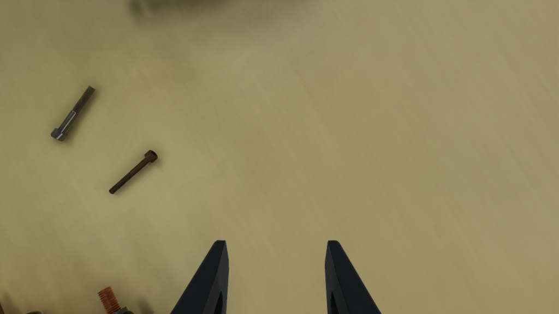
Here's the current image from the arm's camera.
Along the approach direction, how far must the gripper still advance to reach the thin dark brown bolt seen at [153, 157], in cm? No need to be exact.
10 centimetres
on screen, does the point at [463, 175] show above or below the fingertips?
above
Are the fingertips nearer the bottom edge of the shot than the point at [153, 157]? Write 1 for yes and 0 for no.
1
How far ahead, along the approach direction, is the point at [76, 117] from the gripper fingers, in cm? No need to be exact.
12 centimetres
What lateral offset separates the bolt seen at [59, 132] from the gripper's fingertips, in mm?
left by 138 millimetres
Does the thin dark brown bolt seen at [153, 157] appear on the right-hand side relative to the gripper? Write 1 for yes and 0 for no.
0
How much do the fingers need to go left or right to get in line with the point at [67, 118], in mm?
left by 134 millimetres
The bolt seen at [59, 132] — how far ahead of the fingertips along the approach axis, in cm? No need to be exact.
11 centimetres
